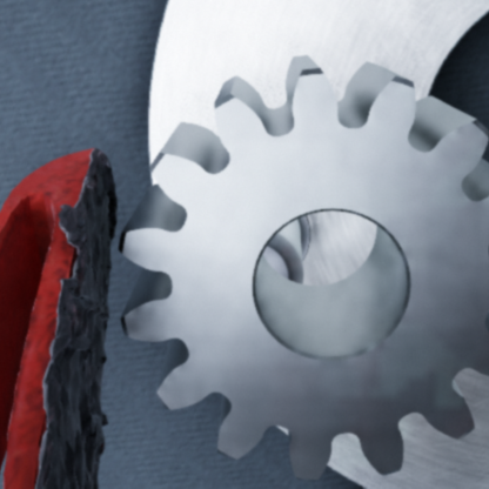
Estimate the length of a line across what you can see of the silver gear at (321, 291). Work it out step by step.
True size: about 4.5 cm
Endpoints: (226, 457), (435, 97)
Size in the image = sqrt((435 - 226)^2 + (457 - 97)^2) = 416 px
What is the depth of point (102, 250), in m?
0.096
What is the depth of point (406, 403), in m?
0.096
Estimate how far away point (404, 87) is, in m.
0.089
